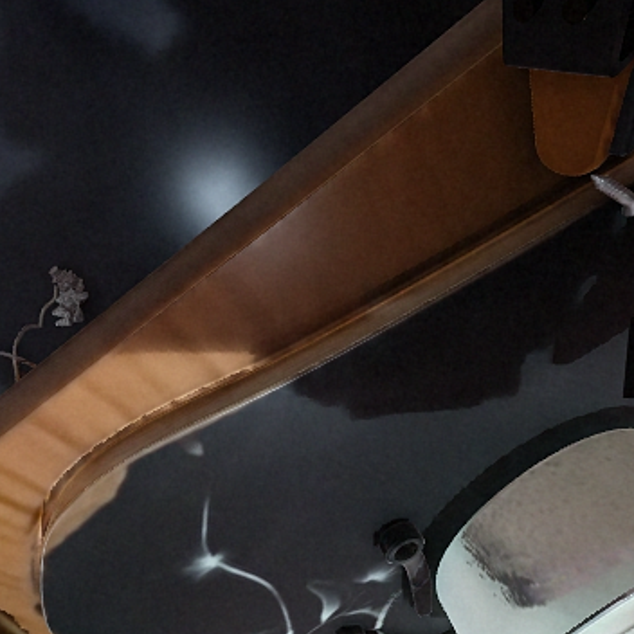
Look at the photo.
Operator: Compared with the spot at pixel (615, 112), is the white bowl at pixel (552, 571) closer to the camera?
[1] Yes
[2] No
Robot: 2
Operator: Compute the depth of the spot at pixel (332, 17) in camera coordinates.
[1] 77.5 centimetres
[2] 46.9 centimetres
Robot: 1
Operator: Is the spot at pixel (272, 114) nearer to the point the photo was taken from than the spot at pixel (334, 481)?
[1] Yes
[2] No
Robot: 2
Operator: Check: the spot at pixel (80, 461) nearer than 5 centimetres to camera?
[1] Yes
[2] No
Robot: 2
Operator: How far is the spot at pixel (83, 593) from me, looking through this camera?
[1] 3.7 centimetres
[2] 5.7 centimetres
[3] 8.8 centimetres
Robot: 3
